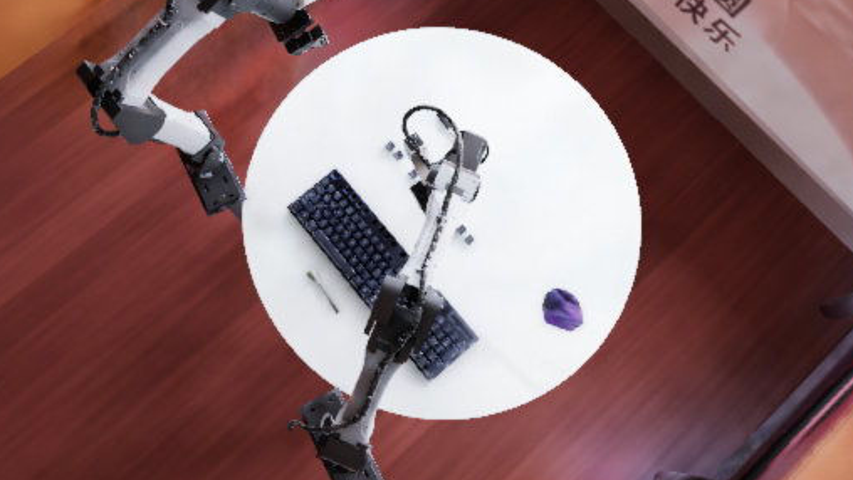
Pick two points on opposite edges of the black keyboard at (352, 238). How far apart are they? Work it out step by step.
Actual span: about 12.6 cm
Edges: (329, 258), (378, 218)
Span in pixels = sqrt((378 - 329)^2 + (258 - 218)^2) = 63 px
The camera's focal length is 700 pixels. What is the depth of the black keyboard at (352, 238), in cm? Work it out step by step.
Distance from the camera = focal length * actual span / span in pixels = 700 * 12.6 / 63 = 140.0 cm
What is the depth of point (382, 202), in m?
1.42
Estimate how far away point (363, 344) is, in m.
1.35
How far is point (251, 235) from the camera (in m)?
1.39
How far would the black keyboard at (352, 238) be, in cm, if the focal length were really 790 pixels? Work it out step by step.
Distance from the camera = focal length * actual span / span in pixels = 790 * 12.6 / 63 = 158.0 cm
